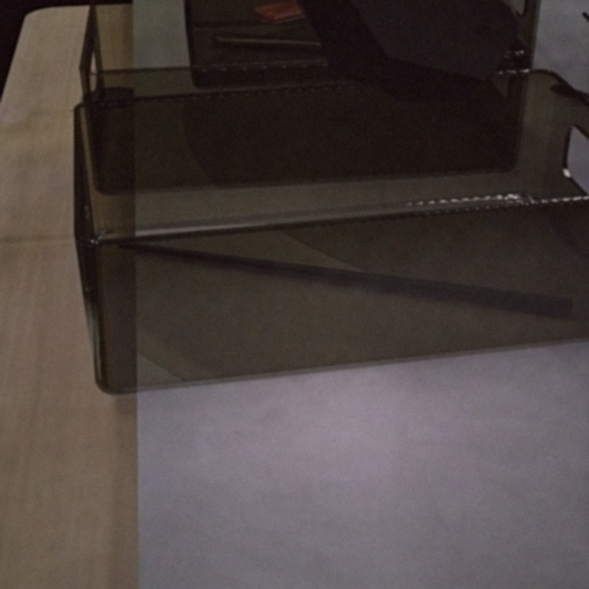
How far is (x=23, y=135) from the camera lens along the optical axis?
0.735 meters

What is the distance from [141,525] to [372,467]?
9.2cm

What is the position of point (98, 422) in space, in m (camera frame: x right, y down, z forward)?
(-0.087, 0.057, 0.462)

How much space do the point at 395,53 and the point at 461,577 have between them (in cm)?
17.7

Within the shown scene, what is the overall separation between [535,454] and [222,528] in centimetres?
12.9

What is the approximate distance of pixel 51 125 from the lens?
2.464 feet

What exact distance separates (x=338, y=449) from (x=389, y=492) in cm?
3.1

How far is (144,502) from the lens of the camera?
384mm

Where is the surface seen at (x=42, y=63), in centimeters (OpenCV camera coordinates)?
(-21.1, -19.4, 86.5)

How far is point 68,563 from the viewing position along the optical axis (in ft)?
1.282

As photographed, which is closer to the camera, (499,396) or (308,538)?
(308,538)

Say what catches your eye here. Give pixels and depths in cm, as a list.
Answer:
- smoky plastic basket [311,237]: 41.7 cm

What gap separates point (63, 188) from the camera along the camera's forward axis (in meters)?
0.663

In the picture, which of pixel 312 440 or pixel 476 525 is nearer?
pixel 476 525

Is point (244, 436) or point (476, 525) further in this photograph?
point (244, 436)

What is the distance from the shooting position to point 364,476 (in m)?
0.398

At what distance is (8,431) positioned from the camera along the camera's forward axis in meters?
0.457

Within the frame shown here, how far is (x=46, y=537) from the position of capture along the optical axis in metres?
0.402
